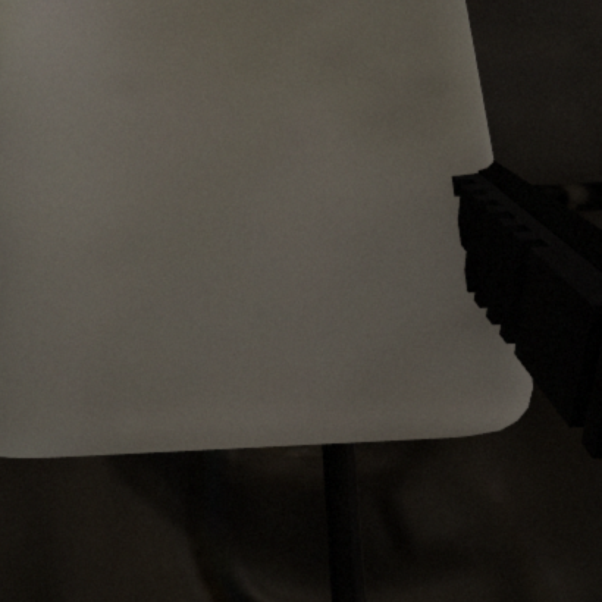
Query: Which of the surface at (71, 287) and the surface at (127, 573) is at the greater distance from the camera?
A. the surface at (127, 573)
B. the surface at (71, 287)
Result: A.
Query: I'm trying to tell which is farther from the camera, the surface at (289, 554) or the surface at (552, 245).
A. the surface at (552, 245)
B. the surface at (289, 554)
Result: B.
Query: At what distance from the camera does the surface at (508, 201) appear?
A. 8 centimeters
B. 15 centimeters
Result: A.
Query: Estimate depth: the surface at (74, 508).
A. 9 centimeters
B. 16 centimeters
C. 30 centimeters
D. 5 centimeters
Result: B.
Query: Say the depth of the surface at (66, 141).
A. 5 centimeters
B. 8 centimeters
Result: B.
